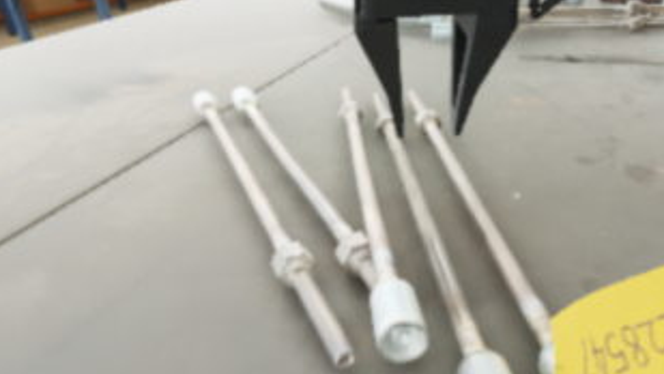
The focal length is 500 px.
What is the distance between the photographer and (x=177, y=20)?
1.13 metres

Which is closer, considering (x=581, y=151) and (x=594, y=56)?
(x=581, y=151)

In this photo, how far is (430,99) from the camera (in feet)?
2.06

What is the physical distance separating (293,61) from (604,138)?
19.38 inches

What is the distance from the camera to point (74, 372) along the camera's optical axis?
30.9cm

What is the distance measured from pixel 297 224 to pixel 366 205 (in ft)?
0.22

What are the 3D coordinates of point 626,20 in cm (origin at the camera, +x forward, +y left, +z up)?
(83.2, -53.0, 29.9)

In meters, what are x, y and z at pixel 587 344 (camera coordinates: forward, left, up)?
(0.226, -0.120, -0.073)

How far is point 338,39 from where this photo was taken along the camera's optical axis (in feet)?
2.98

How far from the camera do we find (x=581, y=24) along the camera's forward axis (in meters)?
0.82

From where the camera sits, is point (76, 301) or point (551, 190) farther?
point (551, 190)

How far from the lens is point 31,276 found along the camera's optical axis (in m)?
0.39

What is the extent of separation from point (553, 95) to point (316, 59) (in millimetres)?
380

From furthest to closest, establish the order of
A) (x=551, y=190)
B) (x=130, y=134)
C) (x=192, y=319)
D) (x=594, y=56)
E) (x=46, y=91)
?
(x=46, y=91)
(x=594, y=56)
(x=130, y=134)
(x=551, y=190)
(x=192, y=319)

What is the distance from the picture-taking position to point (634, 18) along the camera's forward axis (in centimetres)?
81.4

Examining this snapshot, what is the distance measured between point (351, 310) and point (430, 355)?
0.199 feet

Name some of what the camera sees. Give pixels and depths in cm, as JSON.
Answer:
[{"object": "metal tube", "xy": [592, 342], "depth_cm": 22.4}]

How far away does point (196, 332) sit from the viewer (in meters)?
0.33
